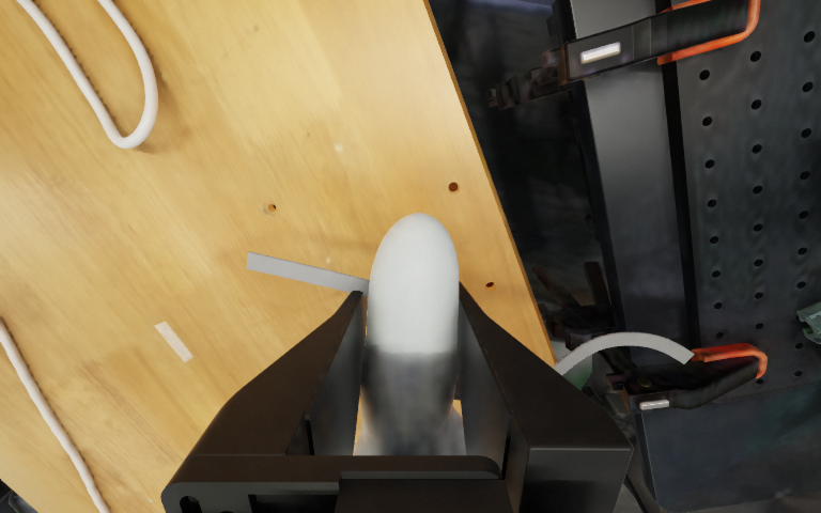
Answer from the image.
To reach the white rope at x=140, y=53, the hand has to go left.
